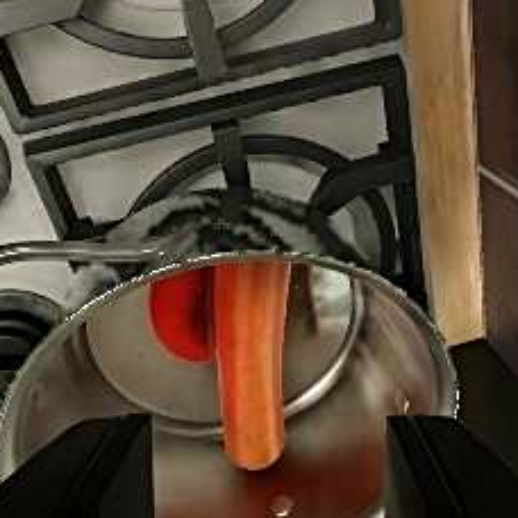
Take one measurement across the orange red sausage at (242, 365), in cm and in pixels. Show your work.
Actual size ≈ 2.2 cm
Edge pixels: (218, 365), (281, 365)
Size in pixels = 281 - 218 = 63 px
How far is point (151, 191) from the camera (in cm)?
18.6
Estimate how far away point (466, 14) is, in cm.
20.9
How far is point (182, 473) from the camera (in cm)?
20.4
